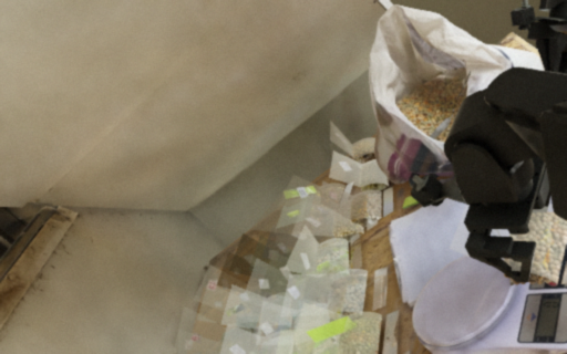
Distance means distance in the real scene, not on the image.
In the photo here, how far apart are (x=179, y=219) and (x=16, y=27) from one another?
99.8 cm

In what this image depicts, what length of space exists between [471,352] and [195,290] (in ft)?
3.434

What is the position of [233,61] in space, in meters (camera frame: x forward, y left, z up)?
(1.320, 0.104, 0.239)

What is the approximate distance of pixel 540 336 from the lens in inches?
27.79

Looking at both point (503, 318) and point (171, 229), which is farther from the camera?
point (171, 229)

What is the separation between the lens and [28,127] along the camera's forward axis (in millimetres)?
1150

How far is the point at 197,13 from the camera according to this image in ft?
3.683

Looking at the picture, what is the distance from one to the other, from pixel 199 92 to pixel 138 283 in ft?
1.625

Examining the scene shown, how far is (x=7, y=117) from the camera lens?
1095 millimetres

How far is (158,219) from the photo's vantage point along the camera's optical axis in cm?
177.0

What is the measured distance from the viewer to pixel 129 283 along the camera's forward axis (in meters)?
1.496

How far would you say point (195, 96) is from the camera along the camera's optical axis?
1363mm

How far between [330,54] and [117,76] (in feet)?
1.847

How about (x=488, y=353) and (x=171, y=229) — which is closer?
(x=488, y=353)

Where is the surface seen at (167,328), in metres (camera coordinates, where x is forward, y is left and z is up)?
(1.509, 0.273, -0.356)

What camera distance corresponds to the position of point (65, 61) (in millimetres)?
1047

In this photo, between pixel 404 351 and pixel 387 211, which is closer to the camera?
pixel 404 351
